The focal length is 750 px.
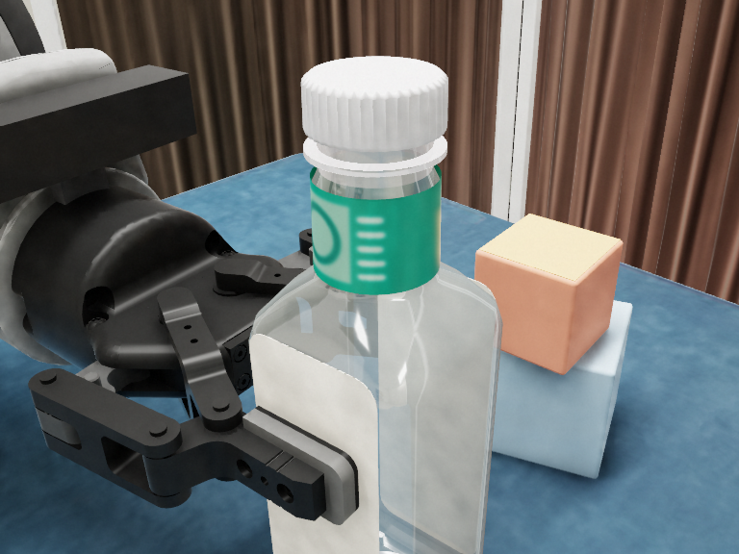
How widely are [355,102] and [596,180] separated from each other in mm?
758

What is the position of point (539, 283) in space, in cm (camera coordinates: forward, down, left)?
(32.2, 0.3, -7.3)

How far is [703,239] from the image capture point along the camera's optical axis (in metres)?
0.78

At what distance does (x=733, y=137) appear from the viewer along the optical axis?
72.2 cm

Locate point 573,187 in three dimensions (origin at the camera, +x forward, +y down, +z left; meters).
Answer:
(0.921, -0.111, -0.251)

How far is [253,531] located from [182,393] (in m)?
0.12

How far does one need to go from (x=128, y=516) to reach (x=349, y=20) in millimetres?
668

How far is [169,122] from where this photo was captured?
0.30 meters

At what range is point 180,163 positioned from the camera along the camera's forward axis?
904 millimetres

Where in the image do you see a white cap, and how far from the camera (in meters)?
(356, 90), 0.171 meters

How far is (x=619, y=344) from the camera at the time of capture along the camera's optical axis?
35.5 centimetres

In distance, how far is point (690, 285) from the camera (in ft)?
2.64

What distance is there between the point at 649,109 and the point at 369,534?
2.258 ft

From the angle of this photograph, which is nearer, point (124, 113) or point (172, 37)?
point (124, 113)

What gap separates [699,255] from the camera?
0.79 metres

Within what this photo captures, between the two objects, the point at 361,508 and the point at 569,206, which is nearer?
the point at 361,508

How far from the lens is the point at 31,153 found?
25.6 cm
